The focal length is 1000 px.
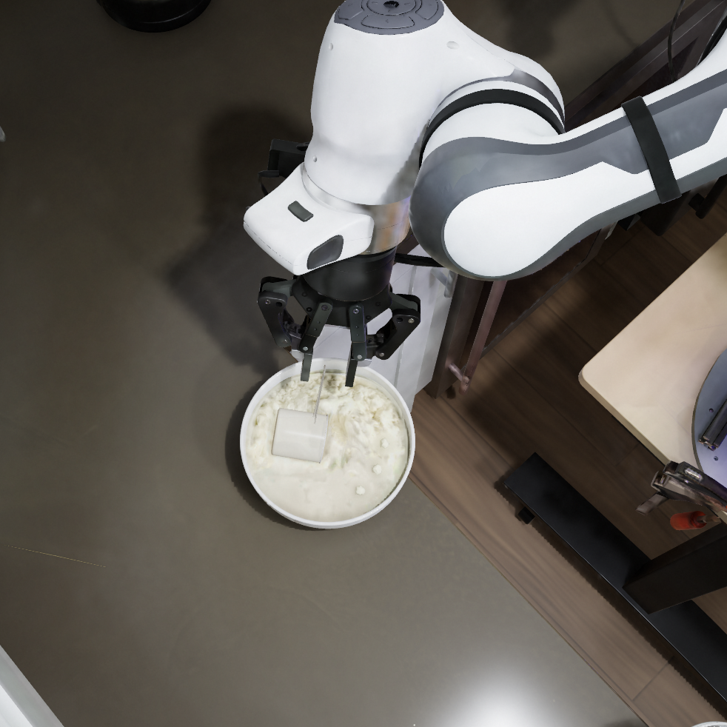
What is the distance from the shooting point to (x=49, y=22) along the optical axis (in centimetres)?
117.6

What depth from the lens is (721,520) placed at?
114.9cm

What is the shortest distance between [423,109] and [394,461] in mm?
378

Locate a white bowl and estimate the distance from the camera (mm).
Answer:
(295, 370), 966 mm

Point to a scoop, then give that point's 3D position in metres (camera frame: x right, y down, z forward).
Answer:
(299,439), at (-0.059, 0.070, 0.916)

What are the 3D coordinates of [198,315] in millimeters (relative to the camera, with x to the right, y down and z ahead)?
(-173, -50, 1049)

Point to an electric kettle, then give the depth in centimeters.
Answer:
(181, 5), 114.8 centimeters

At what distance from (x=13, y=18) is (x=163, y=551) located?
0.664 m

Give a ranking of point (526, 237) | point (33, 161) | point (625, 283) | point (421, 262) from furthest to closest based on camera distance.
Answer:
point (625, 283), point (33, 161), point (421, 262), point (526, 237)

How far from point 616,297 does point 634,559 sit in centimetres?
58.8

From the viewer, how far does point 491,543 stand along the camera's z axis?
1906 millimetres

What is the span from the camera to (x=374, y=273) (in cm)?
77.1

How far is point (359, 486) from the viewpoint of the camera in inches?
36.53

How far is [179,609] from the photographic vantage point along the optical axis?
3.091ft

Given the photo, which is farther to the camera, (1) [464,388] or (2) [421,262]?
(1) [464,388]

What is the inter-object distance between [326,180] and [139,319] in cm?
40.7

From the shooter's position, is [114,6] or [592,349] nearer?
[114,6]

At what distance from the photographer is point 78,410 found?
3.311 ft

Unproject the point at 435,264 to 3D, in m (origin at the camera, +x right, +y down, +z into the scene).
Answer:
(0.066, -0.090, 0.911)

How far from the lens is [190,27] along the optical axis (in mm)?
1178
